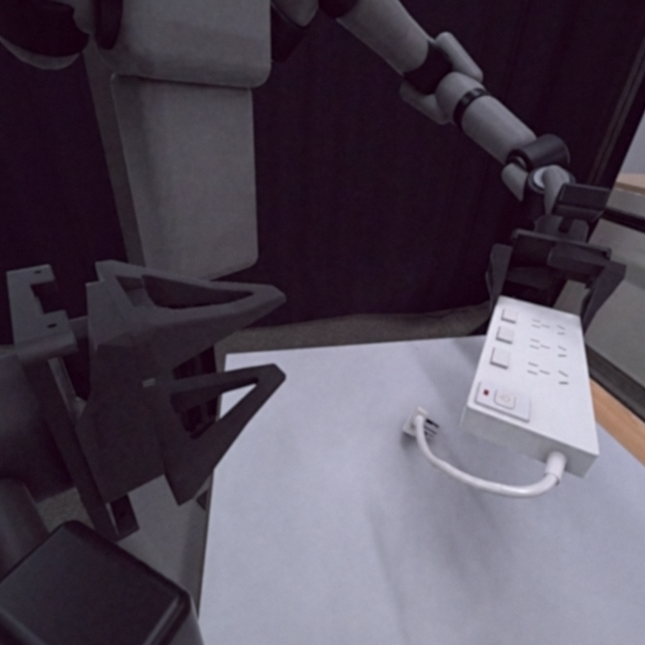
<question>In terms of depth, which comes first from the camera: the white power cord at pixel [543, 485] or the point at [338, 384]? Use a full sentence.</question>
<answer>Checking the white power cord at pixel [543, 485] against the point at [338, 384], the one with less depth is the white power cord at pixel [543, 485].</answer>
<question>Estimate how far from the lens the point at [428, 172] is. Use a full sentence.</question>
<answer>The z-distance from the camera to the point at [428, 172] is 146.0cm.</answer>
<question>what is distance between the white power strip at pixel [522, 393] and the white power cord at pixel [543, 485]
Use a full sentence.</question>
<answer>In the real scene, the white power strip at pixel [522, 393] and the white power cord at pixel [543, 485] are separated by 7.2cm, point to point.</answer>
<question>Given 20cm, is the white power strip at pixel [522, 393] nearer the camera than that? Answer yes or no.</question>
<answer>No.</answer>
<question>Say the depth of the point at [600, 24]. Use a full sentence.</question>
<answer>The point at [600, 24] lies at roughly 120.6cm from the camera.</answer>
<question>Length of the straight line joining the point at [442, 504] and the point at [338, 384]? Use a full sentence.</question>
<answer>Taking depth into account, the point at [442, 504] and the point at [338, 384] are 20.5cm apart.</answer>
